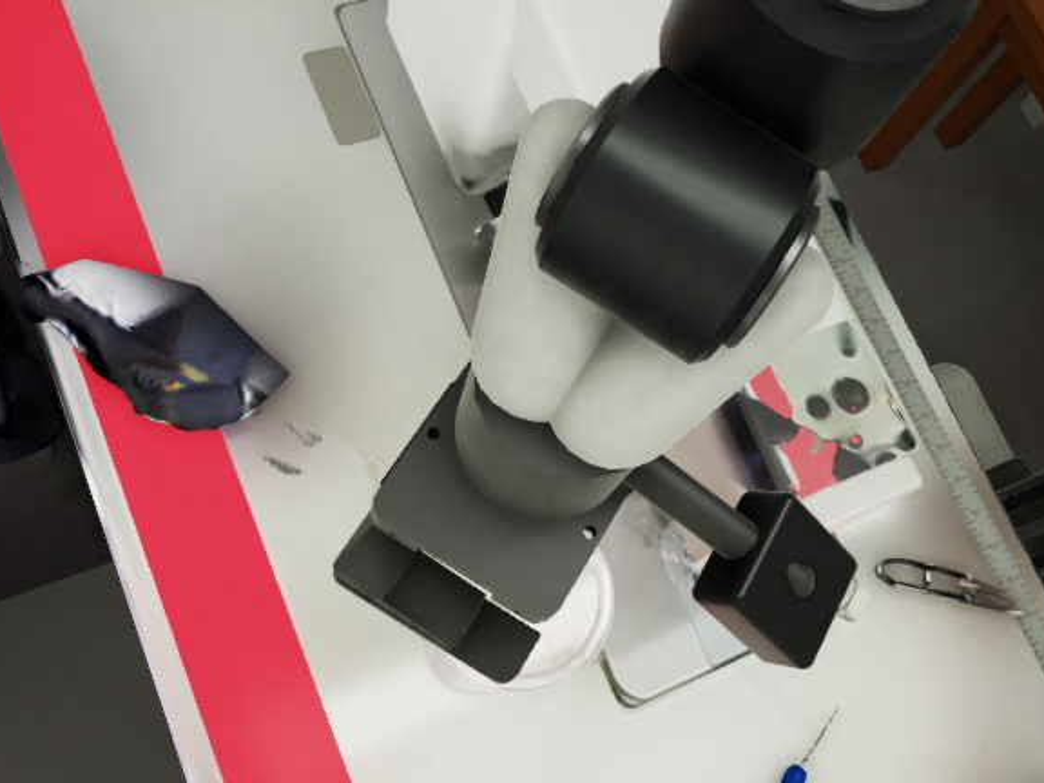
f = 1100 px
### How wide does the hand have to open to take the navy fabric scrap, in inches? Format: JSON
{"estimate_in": 3.0}

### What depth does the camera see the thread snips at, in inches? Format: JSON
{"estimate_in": 28.6}

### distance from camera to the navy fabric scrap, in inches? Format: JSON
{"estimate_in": 25.8}

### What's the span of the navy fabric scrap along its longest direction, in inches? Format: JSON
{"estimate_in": 5.5}

